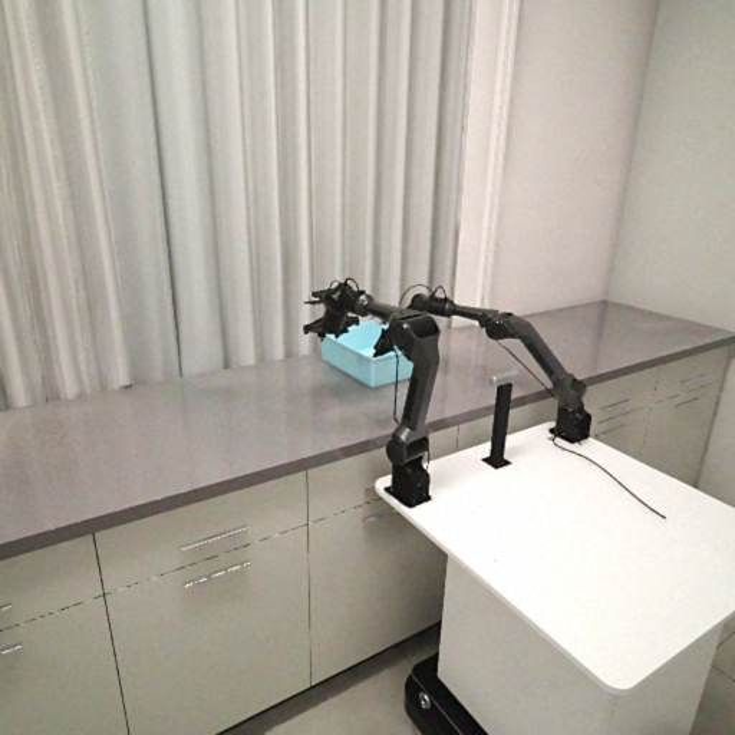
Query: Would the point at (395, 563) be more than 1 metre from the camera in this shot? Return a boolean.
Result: True
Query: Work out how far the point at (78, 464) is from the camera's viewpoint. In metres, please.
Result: Approximately 1.34 metres.
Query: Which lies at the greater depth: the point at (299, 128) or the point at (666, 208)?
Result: The point at (666, 208).
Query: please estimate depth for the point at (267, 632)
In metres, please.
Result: Approximately 1.52 metres.
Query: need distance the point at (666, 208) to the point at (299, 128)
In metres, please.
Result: Approximately 1.67 metres.
